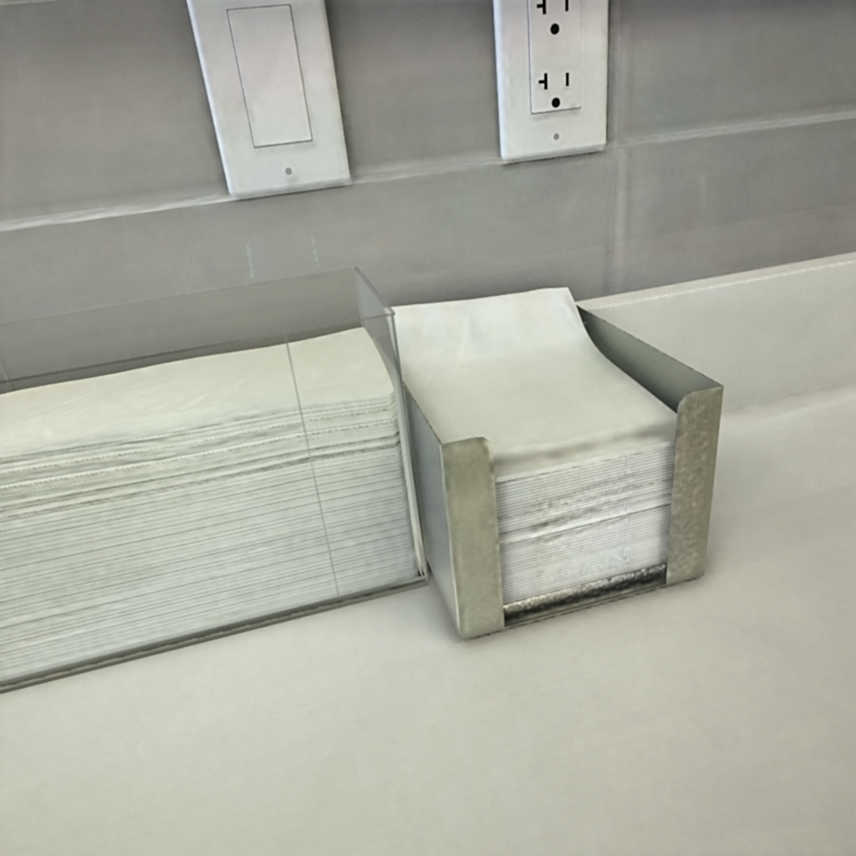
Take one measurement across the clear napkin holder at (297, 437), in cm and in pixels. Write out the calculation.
True size ~ 19.1 cm
Edges: (165, 297), (219, 638)
Size in pixels = sqrt((219 - 165)**2 + (638 - 297)**2) = 345 px
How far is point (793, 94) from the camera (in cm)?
45.1
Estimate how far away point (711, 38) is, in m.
0.422
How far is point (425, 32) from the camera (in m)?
0.379
